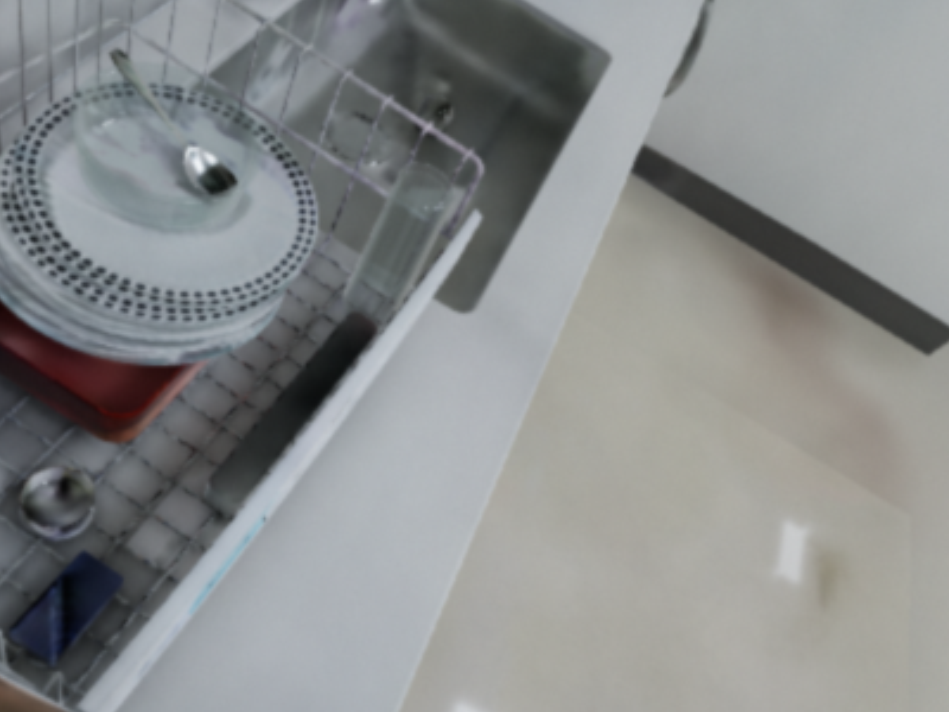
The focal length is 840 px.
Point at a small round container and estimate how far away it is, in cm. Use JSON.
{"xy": [55, 492], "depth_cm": 65.8}
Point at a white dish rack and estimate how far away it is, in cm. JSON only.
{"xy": [117, 677], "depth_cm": 48.8}
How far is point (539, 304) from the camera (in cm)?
98.7
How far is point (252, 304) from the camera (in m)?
0.727
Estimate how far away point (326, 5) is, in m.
1.286
